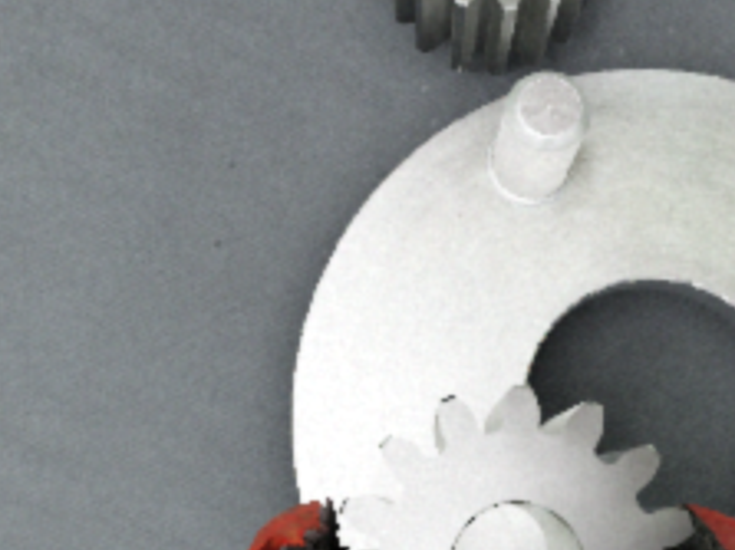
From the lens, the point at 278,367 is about 0.164 m away.
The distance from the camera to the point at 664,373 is 0.159 m.
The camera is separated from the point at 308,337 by 0.157 m.
